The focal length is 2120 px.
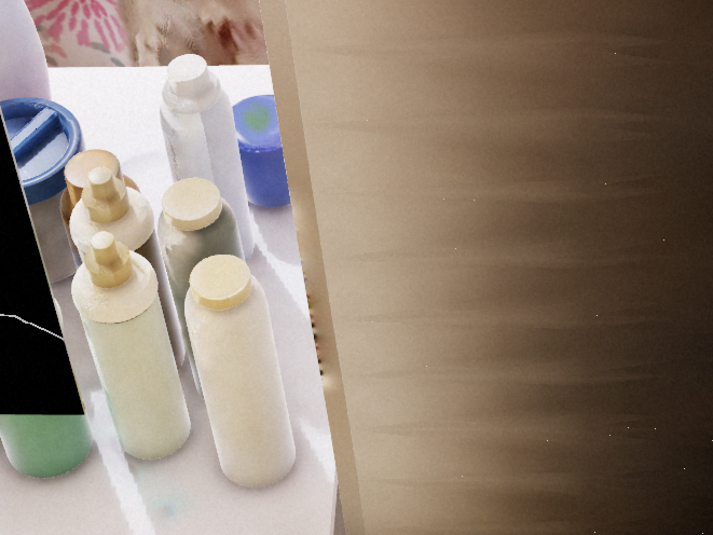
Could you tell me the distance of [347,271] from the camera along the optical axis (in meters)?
1.11

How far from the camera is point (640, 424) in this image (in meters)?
1.19

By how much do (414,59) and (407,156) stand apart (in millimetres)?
65

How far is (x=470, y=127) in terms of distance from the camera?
3.365ft

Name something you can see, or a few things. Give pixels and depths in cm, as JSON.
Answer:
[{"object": "cream bottle", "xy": [240, 333], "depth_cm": 119.4}, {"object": "pale green bottle", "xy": [118, 350], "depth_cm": 124.3}]

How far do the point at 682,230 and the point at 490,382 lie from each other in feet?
0.53

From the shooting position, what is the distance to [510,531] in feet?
4.19

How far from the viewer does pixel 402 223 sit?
3.541 feet

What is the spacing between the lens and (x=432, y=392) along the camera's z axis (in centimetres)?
118.1

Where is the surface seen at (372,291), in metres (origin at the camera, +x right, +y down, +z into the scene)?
(0.009, 0.013, 1.120)

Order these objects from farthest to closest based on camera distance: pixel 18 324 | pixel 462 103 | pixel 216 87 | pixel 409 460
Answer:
pixel 216 87 → pixel 409 460 → pixel 18 324 → pixel 462 103

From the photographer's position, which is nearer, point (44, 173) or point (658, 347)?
point (658, 347)

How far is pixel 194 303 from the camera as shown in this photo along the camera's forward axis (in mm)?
1193

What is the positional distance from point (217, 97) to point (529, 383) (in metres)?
0.29

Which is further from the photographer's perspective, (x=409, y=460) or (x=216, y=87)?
(x=216, y=87)

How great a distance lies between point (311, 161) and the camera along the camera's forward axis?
1.05 meters

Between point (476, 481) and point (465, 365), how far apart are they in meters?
0.11

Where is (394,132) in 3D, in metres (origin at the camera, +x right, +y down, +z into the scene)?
(0.018, -0.066, 1.032)
